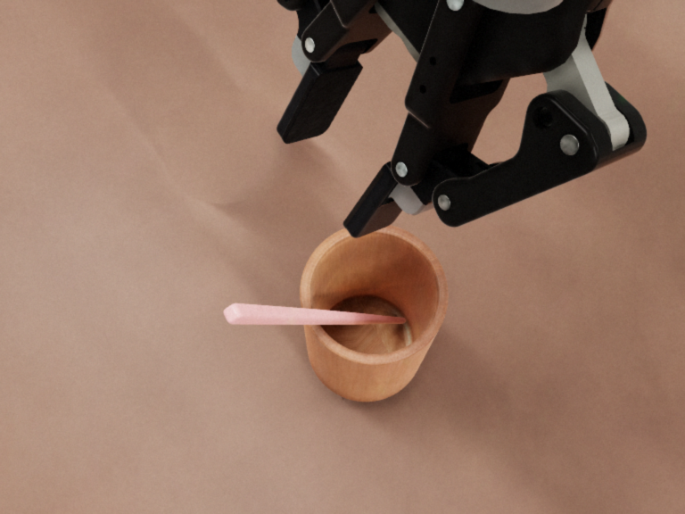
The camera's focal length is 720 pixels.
Depth reading at the pink chopstick near [293, 318]? Report lengths in inches. No need to be exact. Tell me briefly.
=> 14 inches or so.
Between the point at [495, 424] and the point at [387, 114], which is nearer the lens? Answer in a sentence.
=> I'd say the point at [495, 424].
Guess how far the point at [422, 177] is from the lens. Report lengths in inches. No need to be exact. Answer in a sentence.
=> The depth is 9 inches.
What's the length of the vector from the point at [30, 26] to the pink chopstick near [293, 318]? Report lengths in inches. No need to be exact. Tell me briefly.
=> Best guess: 16 inches.
From the camera, how far is the point at [7, 198]? Report lengths in inches. No need to be exact. Tell me briefly.
=> Close to 22 inches.
What is the distance between the camera and the point at [30, 26]? Report lengths in inches. No need to be exact. Answer in a sentence.
=> Its depth is about 24 inches.
How far away does the point at [464, 299] sit from the point where this was shot? Report lengths in inches. No need to be exact. Answer in a sentence.
=> That's 21 inches.
What's the distance to the point at [126, 87] from the camera position? Report lengths in inches. No need to be exact. Answer in a sentence.
=> I'd say 23 inches.
